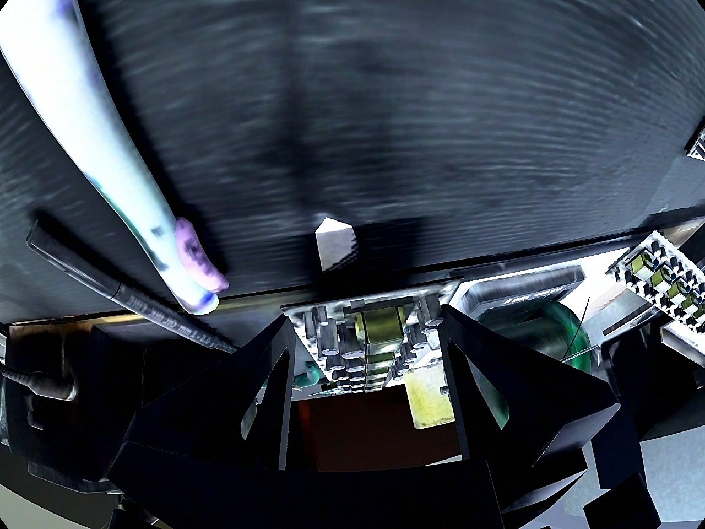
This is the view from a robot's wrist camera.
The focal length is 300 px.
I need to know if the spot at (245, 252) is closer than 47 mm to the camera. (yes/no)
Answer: no
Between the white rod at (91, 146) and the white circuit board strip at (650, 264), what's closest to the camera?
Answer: The white rod is in front.
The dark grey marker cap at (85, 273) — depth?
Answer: Depth: 85 mm.
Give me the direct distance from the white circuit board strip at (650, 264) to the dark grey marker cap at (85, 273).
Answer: Roughly 364 mm in a straight line.
